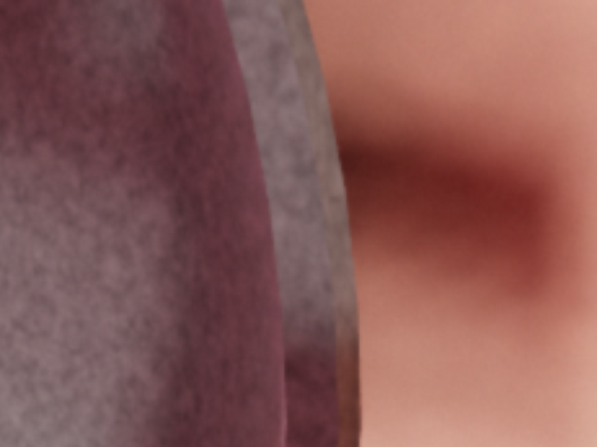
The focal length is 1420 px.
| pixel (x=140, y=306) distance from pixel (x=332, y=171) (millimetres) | 92 |
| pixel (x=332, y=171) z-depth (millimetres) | 165 |
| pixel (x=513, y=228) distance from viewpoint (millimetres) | 220 |
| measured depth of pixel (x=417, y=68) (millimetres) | 224 |
